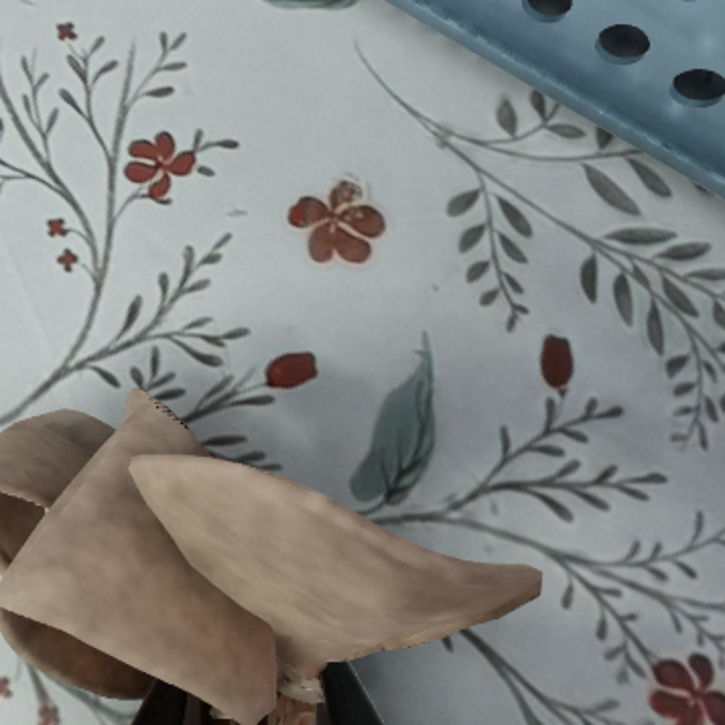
pixel x=309, y=82 depth (from camera): 4.5 in
line length the beige fabric bow near x=234, y=541 to pixel x=303, y=25: 4.0 in
range offset pixel x=303, y=25 behind pixel x=47, y=492: 2.2 in
deeper object, the beige fabric bow near x=234, y=541 vs pixel x=346, y=464: pixel x=346, y=464
camera-to-pixel x=126, y=19 distance: 4.2 in
pixel x=661, y=472 z-depth: 4.8 in
distance from camera to pixel x=711, y=484: 4.8 in
